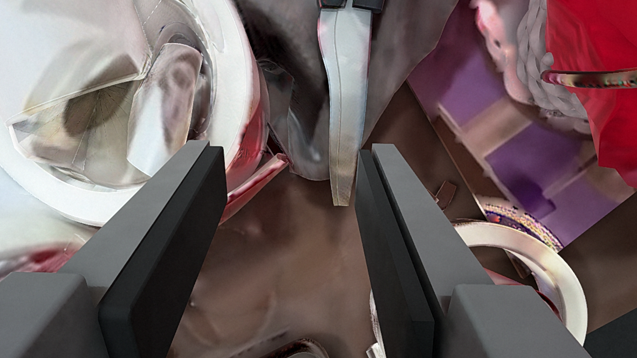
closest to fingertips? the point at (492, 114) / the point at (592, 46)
the point at (592, 46)
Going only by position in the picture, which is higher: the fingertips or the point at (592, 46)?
the point at (592, 46)
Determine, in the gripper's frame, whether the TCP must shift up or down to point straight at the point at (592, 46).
up
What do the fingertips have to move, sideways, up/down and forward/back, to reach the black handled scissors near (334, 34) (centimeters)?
right by 1.4 centimetres; up by 1.8 centimetres; forward by 10.0 centimetres
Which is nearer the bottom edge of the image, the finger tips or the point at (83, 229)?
the point at (83, 229)
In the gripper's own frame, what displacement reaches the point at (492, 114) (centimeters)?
right by 10.1 centimetres; down by 2.4 centimetres; forward by 13.4 centimetres
